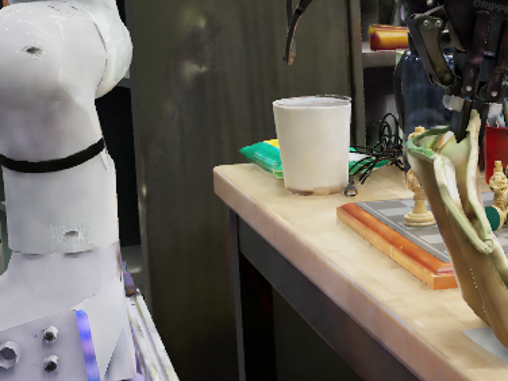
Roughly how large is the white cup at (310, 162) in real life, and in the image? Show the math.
Physical size ~ 11.8 cm
Endpoints: (310, 195), (312, 106)
Size in the image = sqrt((312 - 310)**2 + (195 - 106)**2) = 89 px
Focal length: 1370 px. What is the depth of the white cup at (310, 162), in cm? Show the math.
Distance = focal length * physical size / size in the image = 1370 * 11.8 / 89 = 181.6 cm
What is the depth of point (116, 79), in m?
1.425
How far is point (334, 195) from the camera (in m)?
1.798
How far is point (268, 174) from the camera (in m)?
1.974
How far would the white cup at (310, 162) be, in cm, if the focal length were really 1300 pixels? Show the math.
Distance = focal length * physical size / size in the image = 1300 * 11.8 / 89 = 172.4 cm
